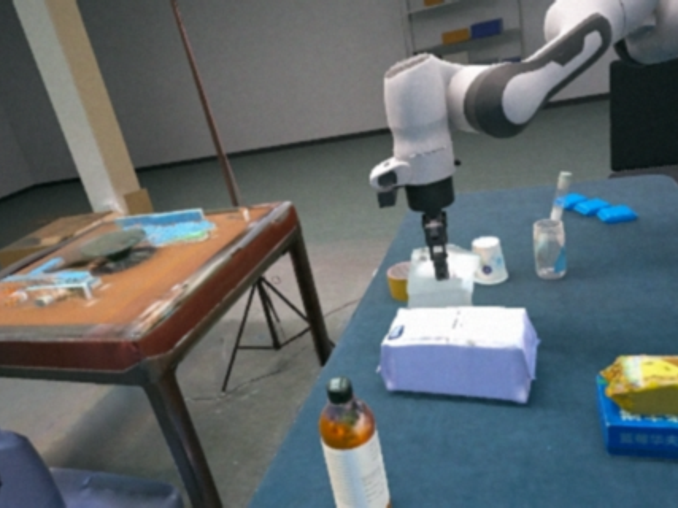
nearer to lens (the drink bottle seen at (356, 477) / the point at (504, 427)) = The drink bottle seen at (356, 477).
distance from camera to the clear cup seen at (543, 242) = 108cm.
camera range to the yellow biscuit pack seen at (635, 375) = 67cm.
